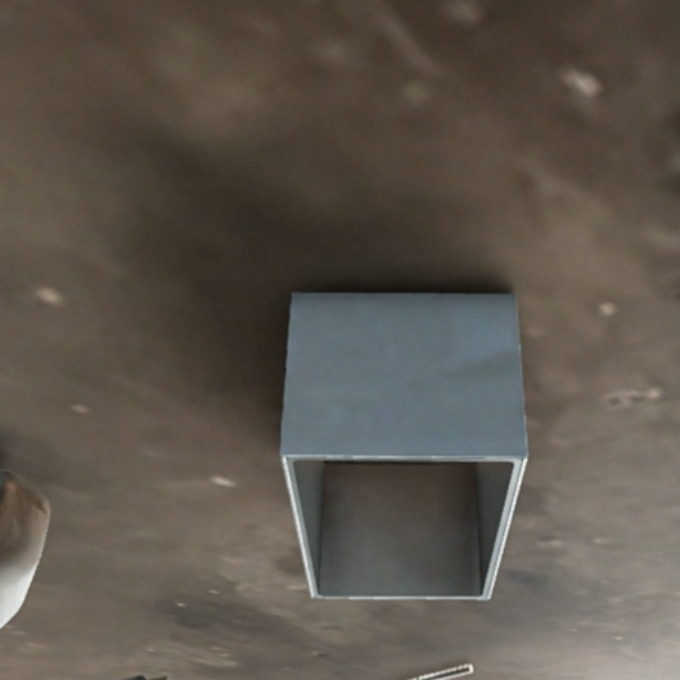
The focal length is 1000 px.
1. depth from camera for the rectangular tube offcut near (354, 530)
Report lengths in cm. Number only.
14
